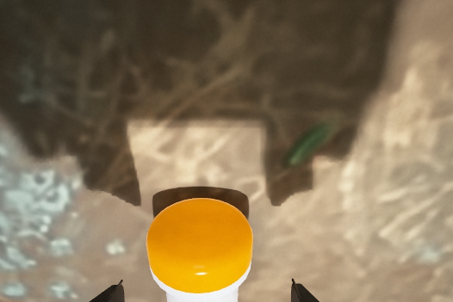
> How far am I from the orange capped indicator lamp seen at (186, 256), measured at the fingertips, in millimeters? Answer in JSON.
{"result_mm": 9}
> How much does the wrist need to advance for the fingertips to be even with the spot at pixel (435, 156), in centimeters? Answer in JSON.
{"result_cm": 2.8}
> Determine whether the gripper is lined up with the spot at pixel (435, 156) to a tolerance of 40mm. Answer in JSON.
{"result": false}
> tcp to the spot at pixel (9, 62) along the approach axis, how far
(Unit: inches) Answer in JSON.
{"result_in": 0.9}
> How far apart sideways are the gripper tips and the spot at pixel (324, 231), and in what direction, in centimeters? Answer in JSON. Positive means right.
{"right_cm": 3.3}
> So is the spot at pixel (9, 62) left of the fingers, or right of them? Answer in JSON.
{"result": "left"}
